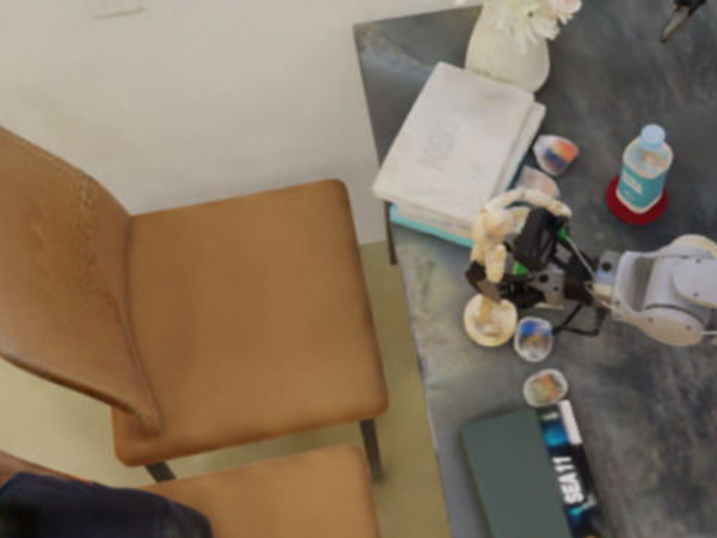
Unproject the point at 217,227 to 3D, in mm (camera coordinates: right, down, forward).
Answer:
(-240, -71, 2083)

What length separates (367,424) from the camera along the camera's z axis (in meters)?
2.04

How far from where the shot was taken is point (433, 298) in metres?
1.67

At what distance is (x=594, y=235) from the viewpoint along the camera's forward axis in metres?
1.69

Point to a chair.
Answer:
(56, 285)

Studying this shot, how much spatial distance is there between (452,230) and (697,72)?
0.48 m

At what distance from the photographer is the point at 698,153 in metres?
1.74

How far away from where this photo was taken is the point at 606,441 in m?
1.56

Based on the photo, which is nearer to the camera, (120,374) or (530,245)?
(530,245)

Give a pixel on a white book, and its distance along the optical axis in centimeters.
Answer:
(465, 116), 170.1 centimeters

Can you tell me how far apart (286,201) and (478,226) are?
30.21 inches

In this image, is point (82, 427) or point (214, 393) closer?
point (214, 393)

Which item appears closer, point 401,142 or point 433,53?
point 401,142

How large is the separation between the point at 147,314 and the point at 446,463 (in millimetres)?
673

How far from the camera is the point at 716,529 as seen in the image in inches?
59.08

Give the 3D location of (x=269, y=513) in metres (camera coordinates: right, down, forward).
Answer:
(-0.134, 0.370, 1.858)

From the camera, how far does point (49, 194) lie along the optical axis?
73.17 inches

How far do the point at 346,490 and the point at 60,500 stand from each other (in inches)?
19.87

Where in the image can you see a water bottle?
(638, 188)

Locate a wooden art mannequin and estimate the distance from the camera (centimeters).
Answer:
(490, 238), 137.5 centimeters

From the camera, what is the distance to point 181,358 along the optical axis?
198.1 centimetres
